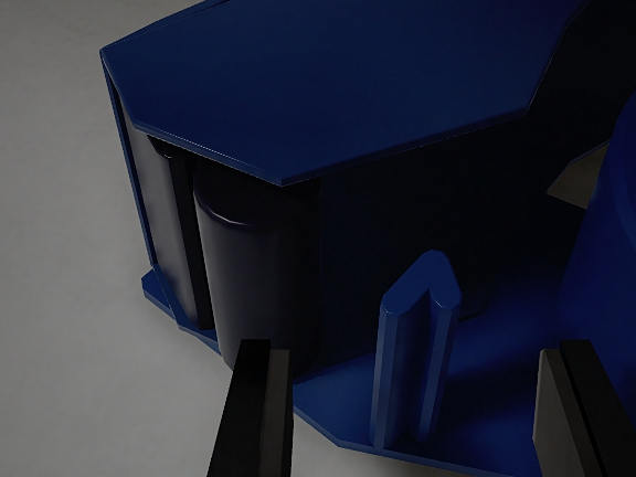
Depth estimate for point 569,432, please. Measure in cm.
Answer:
12 centimetres
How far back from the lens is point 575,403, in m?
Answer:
0.12 metres
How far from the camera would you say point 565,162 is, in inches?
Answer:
8 inches
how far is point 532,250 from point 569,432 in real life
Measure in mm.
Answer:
78 millimetres
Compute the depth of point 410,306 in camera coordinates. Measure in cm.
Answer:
13 centimetres
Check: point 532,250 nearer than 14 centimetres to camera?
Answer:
no
